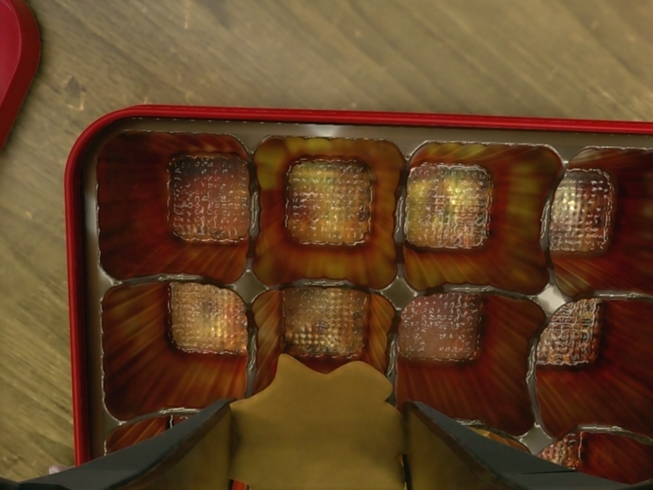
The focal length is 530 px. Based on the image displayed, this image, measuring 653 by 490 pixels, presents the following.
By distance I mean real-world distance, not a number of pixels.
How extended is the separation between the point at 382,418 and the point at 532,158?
0.09 metres

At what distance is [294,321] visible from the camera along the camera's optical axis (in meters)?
0.20

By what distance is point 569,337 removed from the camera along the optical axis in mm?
199

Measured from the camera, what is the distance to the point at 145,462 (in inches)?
3.01

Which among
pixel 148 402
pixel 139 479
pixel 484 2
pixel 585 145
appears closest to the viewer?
pixel 139 479

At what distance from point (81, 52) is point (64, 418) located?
144mm

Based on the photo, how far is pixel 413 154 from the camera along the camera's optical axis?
5.67 inches

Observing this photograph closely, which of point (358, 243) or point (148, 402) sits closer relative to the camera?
point (148, 402)

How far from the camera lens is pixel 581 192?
0.624ft

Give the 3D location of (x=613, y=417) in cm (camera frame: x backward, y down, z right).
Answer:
(-16.8, 5.5, 9.2)

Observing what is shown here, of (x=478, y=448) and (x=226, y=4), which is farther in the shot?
(x=226, y=4)

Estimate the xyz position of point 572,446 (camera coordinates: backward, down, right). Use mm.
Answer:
(-205, 78, 96)

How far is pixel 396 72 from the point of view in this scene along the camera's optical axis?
0.19 meters

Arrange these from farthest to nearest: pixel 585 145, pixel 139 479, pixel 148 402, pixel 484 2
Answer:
pixel 484 2 → pixel 148 402 → pixel 585 145 → pixel 139 479

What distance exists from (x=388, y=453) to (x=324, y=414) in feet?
0.06

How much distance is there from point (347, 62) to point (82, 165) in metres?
0.10

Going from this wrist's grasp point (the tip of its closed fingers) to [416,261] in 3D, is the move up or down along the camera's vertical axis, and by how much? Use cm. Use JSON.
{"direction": "up", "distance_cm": 3.0}

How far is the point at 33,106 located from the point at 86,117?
0.02m

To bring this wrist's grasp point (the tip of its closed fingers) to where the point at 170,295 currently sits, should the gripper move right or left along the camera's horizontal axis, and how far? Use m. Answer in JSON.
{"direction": "left", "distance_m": 0.057}

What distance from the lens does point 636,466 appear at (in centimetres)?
17.4

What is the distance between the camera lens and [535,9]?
18.8 cm

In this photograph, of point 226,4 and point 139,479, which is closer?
point 139,479

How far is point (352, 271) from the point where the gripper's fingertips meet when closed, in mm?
47

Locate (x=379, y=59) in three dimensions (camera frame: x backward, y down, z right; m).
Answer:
(-0.191, -0.067, 0.019)

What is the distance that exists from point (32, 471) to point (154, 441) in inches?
6.71

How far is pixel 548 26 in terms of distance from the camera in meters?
0.19

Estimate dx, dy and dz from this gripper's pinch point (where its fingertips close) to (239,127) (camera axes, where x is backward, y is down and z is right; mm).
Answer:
(-13, -68, -22)
